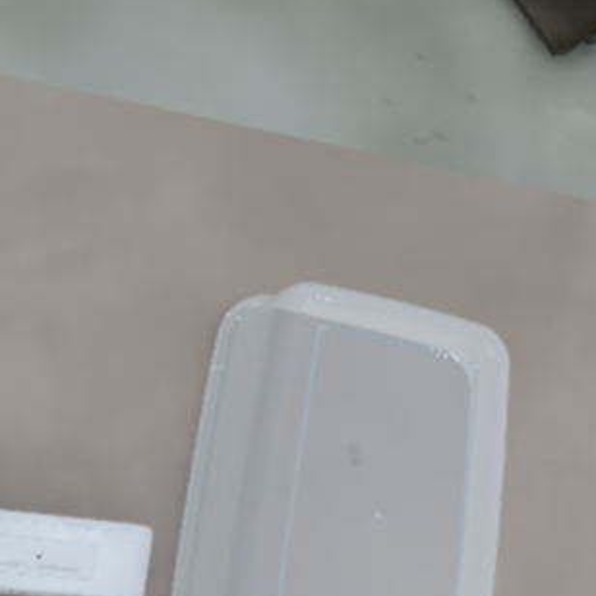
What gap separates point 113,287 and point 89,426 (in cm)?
10.0

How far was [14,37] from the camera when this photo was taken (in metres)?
1.941

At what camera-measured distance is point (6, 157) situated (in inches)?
36.90

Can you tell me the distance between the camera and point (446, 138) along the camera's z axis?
2.114 metres

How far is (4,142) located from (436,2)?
1.363m

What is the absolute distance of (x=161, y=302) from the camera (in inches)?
37.04

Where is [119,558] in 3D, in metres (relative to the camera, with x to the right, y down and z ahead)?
(-0.110, 0.160, 0.812)

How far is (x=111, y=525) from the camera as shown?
2.674 ft

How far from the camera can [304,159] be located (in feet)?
3.303

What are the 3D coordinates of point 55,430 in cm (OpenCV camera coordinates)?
(-16.1, 8.9, 89.3)

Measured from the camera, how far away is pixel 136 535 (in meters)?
0.819

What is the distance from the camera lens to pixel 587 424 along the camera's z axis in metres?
1.017

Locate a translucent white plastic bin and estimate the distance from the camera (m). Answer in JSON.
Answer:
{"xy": [380, 469], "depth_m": 0.846}
